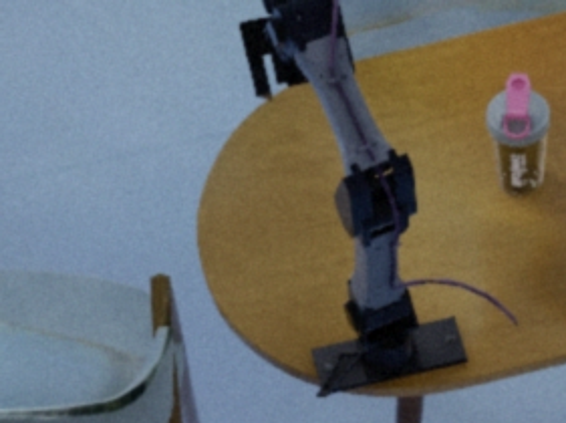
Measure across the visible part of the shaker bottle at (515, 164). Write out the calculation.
Physical size ≈ 6.9 cm
Edges: (495, 165), (543, 163)
Size in pixels = √((543 - 495)² + (165 - 163)²) = 48 px
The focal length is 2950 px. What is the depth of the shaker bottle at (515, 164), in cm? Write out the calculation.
Depth = focal length · physical size / size in pixels = 2950 · 6.9 / 48 = 424.1 cm
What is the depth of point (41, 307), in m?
4.416
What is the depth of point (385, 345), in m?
4.072
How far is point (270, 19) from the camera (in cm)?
393.9
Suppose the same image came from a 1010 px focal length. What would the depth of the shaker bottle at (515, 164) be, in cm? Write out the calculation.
Depth = focal length · physical size / size in pixels = 1010 · 6.9 / 48 = 145.2 cm
